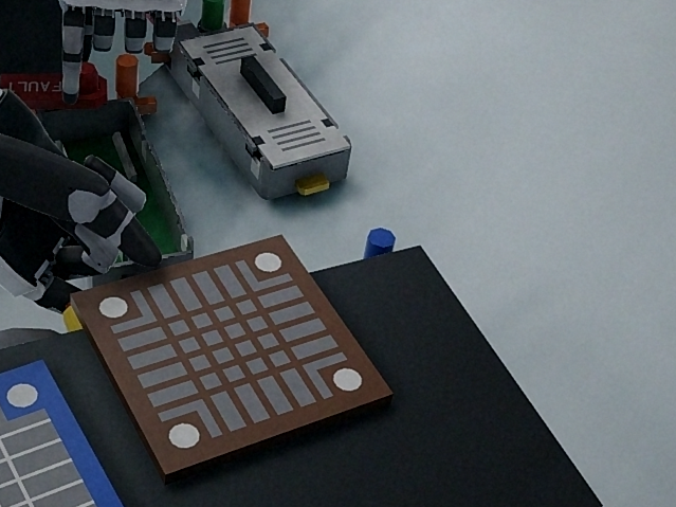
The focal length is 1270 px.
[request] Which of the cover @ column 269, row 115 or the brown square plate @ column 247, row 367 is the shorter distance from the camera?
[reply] the brown square plate
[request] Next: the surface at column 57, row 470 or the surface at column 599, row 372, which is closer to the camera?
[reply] the surface at column 57, row 470
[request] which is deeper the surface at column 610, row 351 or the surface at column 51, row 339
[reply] the surface at column 610, row 351
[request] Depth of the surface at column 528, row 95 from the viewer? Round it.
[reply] 1.01 meters
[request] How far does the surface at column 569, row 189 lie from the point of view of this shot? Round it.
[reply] 0.93 meters
